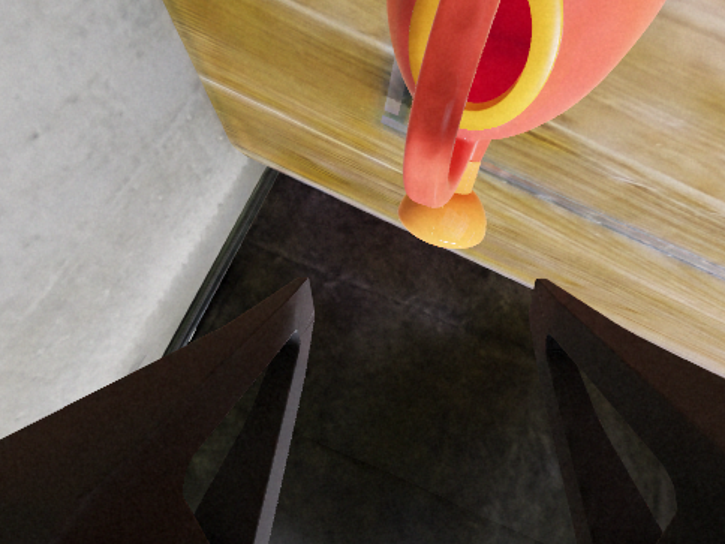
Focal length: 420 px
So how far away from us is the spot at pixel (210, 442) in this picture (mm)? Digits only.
608
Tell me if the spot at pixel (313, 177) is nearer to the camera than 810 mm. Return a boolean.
true
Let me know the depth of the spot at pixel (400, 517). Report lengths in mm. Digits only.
587
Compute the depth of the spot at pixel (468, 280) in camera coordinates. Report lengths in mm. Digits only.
640
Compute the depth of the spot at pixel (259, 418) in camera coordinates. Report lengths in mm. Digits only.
101
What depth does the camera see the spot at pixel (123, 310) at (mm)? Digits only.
585
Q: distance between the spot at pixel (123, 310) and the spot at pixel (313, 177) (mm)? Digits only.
301
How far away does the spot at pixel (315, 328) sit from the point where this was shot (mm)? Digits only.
633
